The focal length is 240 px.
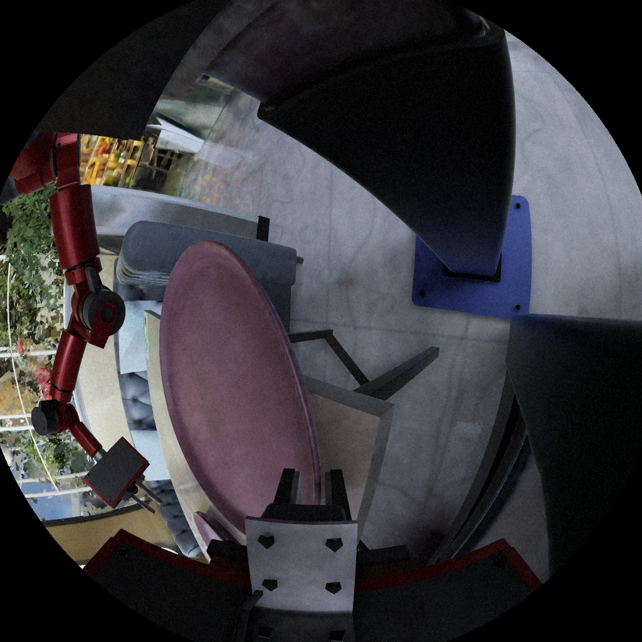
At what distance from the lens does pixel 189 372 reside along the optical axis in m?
0.27

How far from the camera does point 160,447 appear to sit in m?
1.06

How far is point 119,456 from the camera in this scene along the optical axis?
31.5 cm

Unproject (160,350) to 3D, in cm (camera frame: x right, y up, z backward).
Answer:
(-26.5, -4.8, -32.9)

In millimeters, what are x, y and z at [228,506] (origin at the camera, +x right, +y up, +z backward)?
(-128, -257, -240)

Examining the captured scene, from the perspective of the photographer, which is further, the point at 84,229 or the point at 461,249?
the point at 461,249

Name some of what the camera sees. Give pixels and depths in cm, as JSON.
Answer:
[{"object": "purple round dish", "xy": [257, 388], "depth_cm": 17.1}]

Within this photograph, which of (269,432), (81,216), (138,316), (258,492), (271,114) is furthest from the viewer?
(138,316)

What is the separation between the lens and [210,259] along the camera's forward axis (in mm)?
216

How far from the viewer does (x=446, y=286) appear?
71.7 centimetres

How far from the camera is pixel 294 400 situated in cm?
14.5

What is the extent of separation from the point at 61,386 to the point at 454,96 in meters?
0.65

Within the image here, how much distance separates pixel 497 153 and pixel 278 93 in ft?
0.50

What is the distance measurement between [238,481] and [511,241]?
895mm

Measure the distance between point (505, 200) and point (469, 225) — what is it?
0.312 ft

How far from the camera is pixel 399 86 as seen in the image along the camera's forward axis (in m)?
0.07

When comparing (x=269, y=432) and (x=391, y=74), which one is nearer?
(x=391, y=74)

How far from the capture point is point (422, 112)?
0.302 ft
